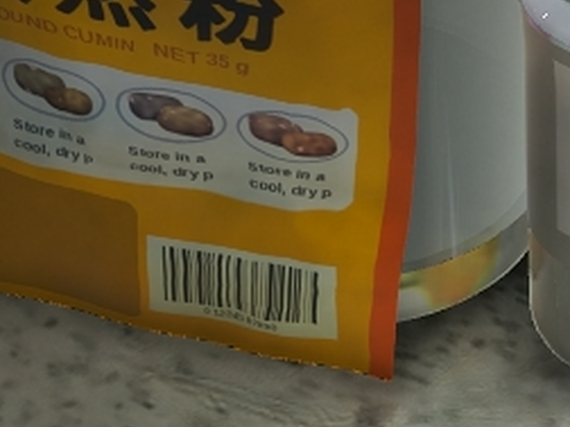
What's the distance from my viewpoint to point (x=315, y=202)? Round it. Write numbers in words.
Answer: Twenty-nine inches.
i need the depth for point (x=491, y=310)
Round it. Write numbers in words.
Answer: Thirty-one inches.
Is the camera more than 20 inches away from point (x=130, y=423)? Answer yes or no.
Answer: Yes.
Find the depth of point (x=236, y=186). Round it. Write numbers in words.
Answer: Thirty inches.
